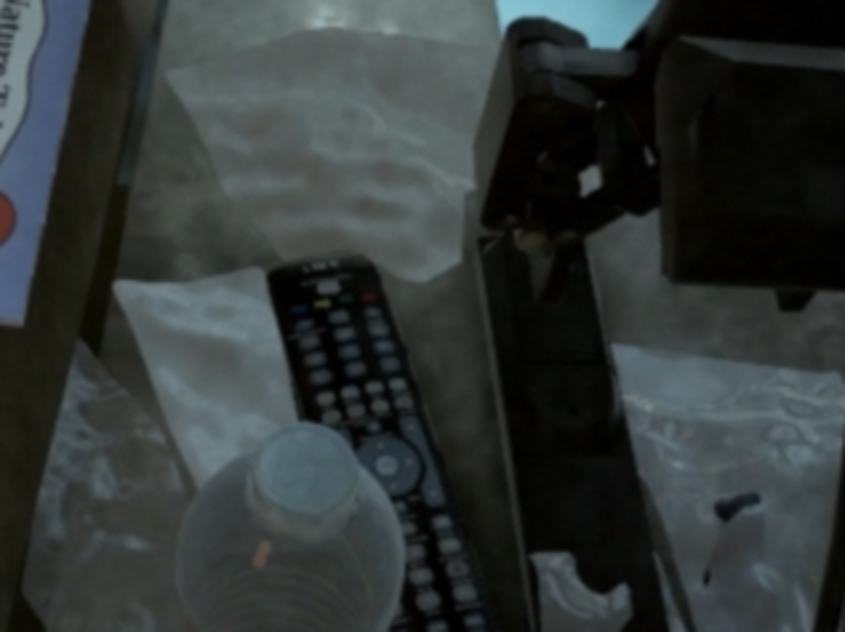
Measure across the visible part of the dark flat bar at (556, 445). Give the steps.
Physical size: about 5.2 cm
Edges: (503, 456), (628, 431)
Apparent size = sqrt((628 - 503)^2 + (456 - 431)^2) = 127 px
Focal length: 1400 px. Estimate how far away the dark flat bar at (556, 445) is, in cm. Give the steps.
Distance from the camera = focal length * physical size / apparent size = 1400 * 5.2 / 127 = 57.3 cm
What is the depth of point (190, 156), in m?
0.637
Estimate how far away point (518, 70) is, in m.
0.348
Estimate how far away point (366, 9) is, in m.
0.693
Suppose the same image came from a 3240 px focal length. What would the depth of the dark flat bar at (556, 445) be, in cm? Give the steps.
Distance from the camera = focal length * physical size / apparent size = 3240 * 5.2 / 127 = 132.7 cm
